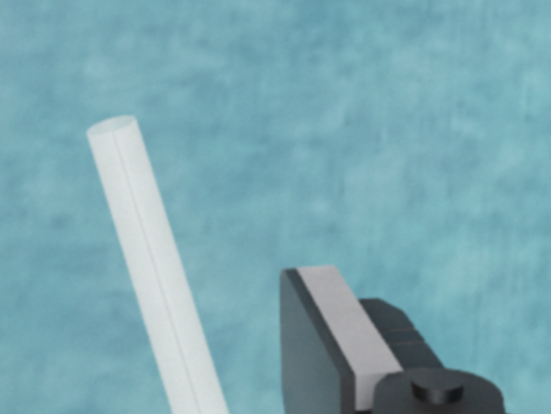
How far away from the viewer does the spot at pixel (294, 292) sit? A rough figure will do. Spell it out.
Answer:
fifteen centimetres
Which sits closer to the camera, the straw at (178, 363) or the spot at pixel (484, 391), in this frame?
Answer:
the spot at pixel (484, 391)
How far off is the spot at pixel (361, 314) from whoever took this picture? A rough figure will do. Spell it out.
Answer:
fourteen centimetres
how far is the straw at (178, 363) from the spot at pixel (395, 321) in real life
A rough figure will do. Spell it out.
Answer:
ten centimetres
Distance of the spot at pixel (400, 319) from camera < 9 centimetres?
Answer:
no
